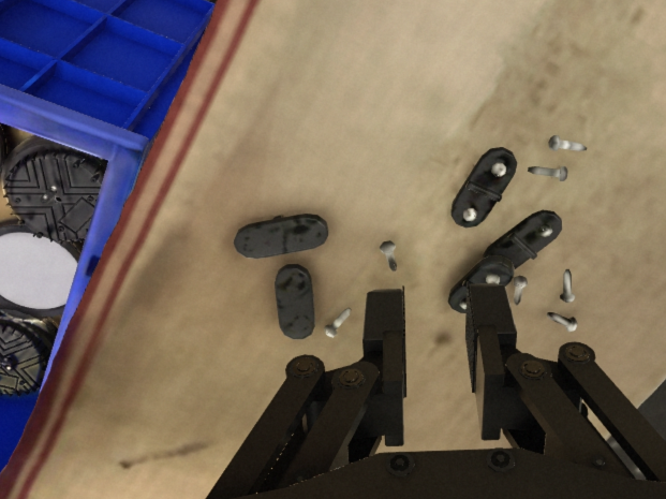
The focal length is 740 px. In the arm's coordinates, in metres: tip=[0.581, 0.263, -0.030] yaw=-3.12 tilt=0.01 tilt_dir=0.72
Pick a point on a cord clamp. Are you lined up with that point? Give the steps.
Cord clamp: pixel (282, 239)
Where the gripper would land: (431, 251)
Error right in the image ≈ -0.038 m
Error up in the image ≈ 0.009 m
Image right, in the arm's axes = (cos(yaw), sin(yaw)) = (cos(-3.12), sin(-3.12)) = (-1.000, -0.022)
Image up, in the arm's axes = (-sin(yaw), cos(yaw)) = (0.022, -1.000)
Move = error right × image right + error up × image up = -0.038 × (-1.000, -0.022) + 0.009 × (0.022, -1.000) = (0.038, -0.008) m
Target = tip + move = (0.581, 0.263) + (0.038, -0.008) = (0.619, 0.255) m
Distance to move = √(0.038² + (-0.008)²) = 0.039 m
Lined up (within 0.02 m)? 0.039 ≥ 0.02, so no
